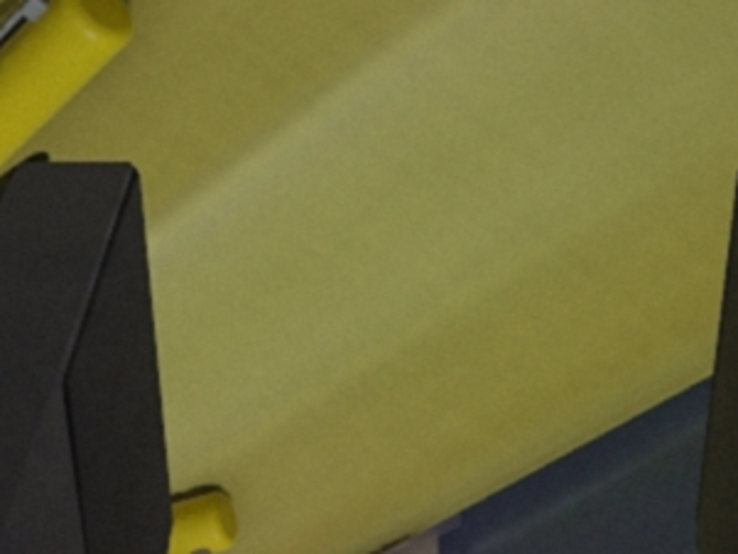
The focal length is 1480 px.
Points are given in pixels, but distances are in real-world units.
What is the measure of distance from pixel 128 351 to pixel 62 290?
0.010m

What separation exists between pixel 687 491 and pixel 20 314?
0.319 metres

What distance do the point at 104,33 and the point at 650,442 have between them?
0.196 meters

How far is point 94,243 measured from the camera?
7.2 centimetres

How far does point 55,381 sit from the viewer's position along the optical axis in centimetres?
6.3

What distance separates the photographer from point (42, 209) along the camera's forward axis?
75 millimetres

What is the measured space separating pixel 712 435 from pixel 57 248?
0.040 m

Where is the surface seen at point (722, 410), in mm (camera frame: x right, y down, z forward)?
(20, 8, 85)

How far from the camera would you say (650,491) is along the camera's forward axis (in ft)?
1.231

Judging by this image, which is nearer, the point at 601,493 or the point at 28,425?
the point at 28,425

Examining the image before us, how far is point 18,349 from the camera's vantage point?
65 millimetres

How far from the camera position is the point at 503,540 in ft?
1.320

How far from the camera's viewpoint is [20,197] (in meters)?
0.076

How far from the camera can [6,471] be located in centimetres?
5.8

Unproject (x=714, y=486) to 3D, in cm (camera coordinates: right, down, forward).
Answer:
(2.0, 1.2, 8.7)

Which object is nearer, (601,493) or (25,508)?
(25,508)

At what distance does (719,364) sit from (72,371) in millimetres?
39

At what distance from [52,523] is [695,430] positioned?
0.327 meters

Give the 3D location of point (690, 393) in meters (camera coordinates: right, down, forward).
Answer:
(0.082, 0.030, 0.380)

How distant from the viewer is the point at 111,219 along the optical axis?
0.074 metres
